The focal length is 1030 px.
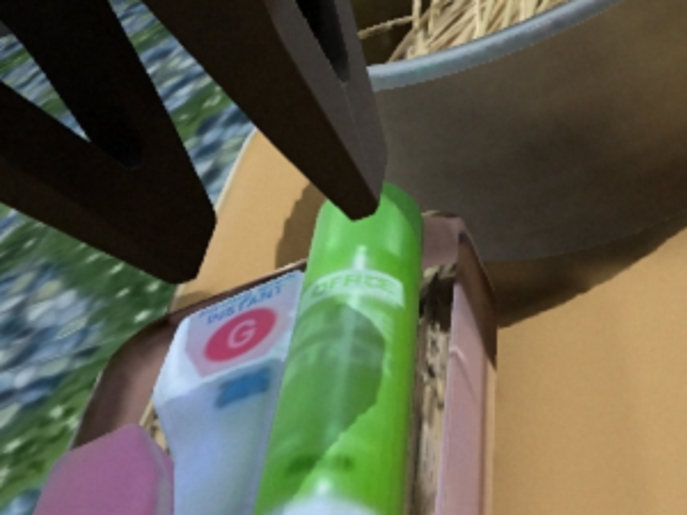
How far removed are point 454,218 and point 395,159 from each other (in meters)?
0.02

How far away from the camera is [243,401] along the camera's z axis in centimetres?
16.4

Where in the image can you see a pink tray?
(475, 317)

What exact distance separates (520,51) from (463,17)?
3.33 inches

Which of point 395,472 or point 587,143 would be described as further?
point 587,143

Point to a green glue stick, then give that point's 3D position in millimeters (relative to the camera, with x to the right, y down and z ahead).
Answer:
[342, 346], at (0, 12, 143)

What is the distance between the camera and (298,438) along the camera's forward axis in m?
0.13

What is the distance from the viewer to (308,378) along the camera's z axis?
139mm

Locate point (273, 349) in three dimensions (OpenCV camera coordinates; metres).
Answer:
(-0.011, 0.015, 0.172)

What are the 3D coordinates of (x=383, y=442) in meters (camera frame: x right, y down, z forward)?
(0.005, 0.024, 0.132)

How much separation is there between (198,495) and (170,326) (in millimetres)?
62

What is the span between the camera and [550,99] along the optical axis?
0.17 meters

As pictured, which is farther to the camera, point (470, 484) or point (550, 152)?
point (550, 152)

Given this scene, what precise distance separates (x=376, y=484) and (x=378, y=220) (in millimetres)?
53

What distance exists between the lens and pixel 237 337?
0.18 m

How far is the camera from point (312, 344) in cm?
14.5

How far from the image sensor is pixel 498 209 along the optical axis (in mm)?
182

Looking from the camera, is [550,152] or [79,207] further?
[550,152]

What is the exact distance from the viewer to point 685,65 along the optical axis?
163 mm
